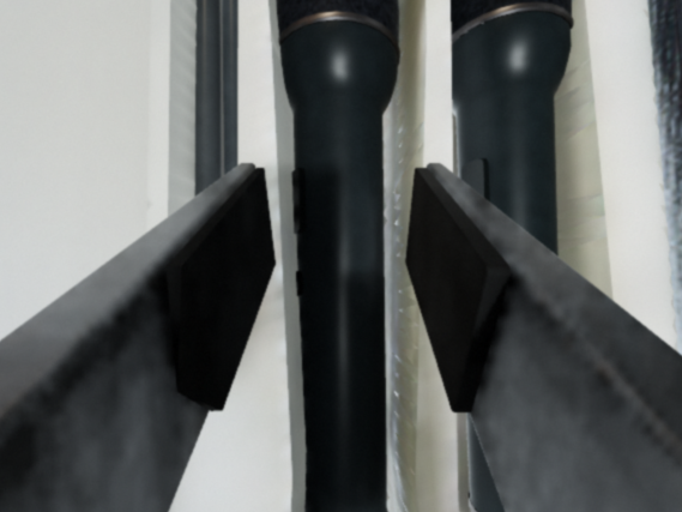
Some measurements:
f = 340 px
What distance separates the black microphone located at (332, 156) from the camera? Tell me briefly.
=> Depth: 11.7 centimetres.
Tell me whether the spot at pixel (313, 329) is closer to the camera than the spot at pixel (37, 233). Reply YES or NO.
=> YES
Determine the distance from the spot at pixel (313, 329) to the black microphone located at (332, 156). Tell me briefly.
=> They're about 6.0 centimetres apart.
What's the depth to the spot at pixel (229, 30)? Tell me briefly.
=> Somewhere near 12.8 centimetres.
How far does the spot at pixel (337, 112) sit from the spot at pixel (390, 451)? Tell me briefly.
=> Just about 12.9 centimetres.
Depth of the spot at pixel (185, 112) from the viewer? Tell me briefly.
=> I'd say 12.1 centimetres.
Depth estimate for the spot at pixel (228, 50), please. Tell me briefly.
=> Somewhere near 12.7 centimetres.
